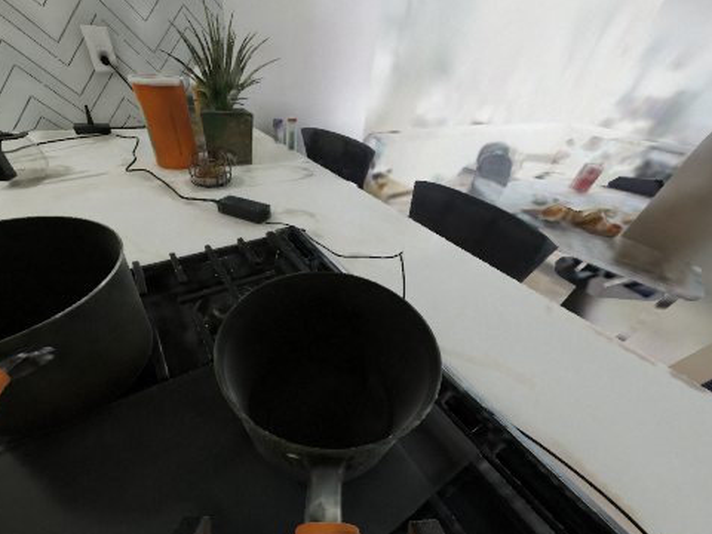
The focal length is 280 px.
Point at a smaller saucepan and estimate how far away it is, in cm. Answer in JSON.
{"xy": [303, 358], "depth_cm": 32.8}
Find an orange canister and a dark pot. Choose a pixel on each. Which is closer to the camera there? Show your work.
Orange canister: at (160, 114), depth ≈ 76.3 cm
Dark pot: at (21, 322), depth ≈ 31.8 cm
Compare the depths: 31.8 < 76.3
Closer to the camera: dark pot
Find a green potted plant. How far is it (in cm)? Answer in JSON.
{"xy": [233, 131], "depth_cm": 86.4}
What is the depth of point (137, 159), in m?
0.911
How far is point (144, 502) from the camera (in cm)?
22.7
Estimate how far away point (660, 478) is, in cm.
29.4
